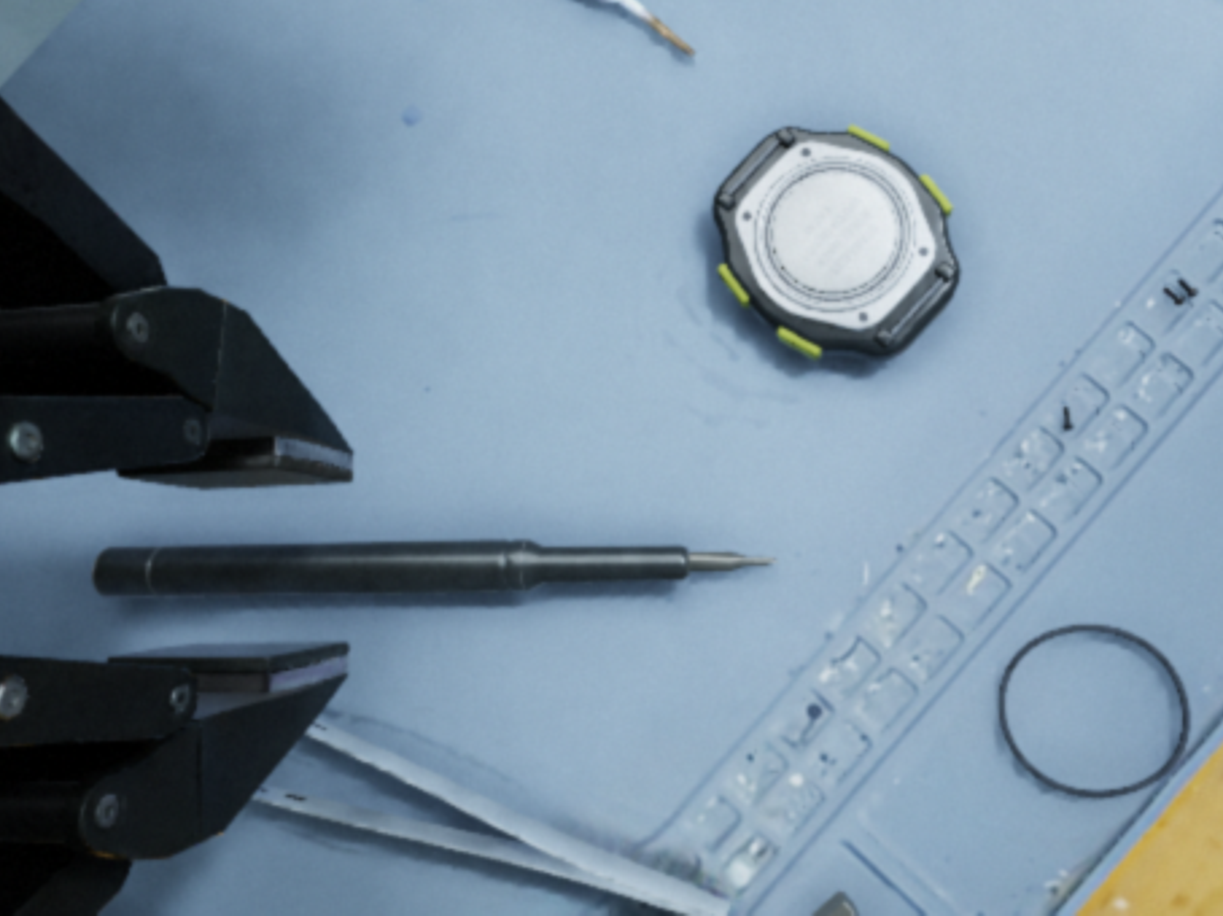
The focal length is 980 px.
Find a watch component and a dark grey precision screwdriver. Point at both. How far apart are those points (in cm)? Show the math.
Watch component: pixel (879, 243), depth ~ 18.5 cm
Dark grey precision screwdriver: pixel (109, 575), depth ~ 19.3 cm
Difference across the image ~ 16.4 cm
Depth difference = 19.3 - 18.5 = 0.8 cm
Straight-line distance = sqrt(difference across the image**2 + depth difference**2) = sqrt(16.4**2 + 0.8**2) = 16.4 cm
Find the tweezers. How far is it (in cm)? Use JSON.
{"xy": [653, 890], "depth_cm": 17.6}
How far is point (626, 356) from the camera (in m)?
0.199
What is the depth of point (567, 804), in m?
0.189
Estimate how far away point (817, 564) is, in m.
0.190
